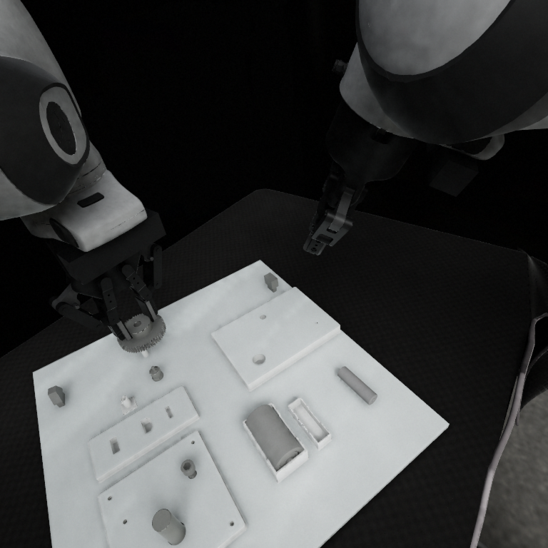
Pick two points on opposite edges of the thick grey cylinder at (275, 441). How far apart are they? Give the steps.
Real span ≈ 6.1 cm
Opposite edges: (252, 411), (290, 461)
Span in the image = √((290 − 252)² + (461 − 411)²) = 63 px
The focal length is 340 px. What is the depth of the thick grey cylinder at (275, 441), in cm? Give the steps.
Depth = focal length × real span ÷ span in the image = 340 × 6.1 ÷ 63 = 32.9 cm
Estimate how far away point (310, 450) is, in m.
0.358
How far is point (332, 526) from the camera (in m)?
0.307
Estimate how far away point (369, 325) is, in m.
0.486
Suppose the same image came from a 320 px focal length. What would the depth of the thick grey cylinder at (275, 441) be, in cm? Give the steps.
Depth = focal length × real span ÷ span in the image = 320 × 6.1 ÷ 63 = 31.0 cm
